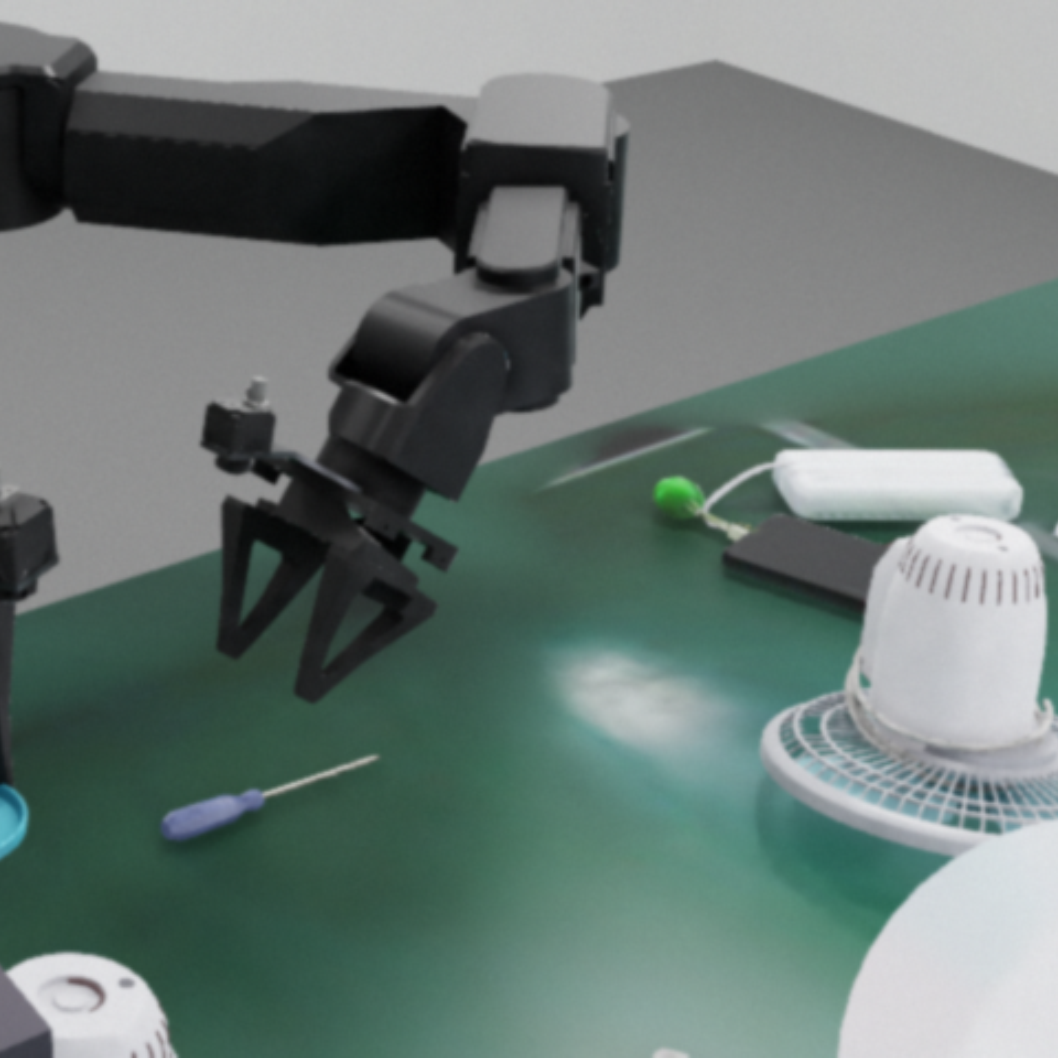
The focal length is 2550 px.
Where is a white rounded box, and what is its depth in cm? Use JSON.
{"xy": [902, 494], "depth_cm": 169.1}
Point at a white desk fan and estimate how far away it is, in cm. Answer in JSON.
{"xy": [948, 684], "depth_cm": 131.6}
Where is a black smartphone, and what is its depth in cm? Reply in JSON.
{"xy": [838, 554], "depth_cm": 162.2}
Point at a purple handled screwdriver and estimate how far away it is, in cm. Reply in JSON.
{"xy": [206, 814], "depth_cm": 131.2}
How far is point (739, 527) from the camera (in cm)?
165.4
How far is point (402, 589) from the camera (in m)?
1.245
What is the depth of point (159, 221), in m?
1.570
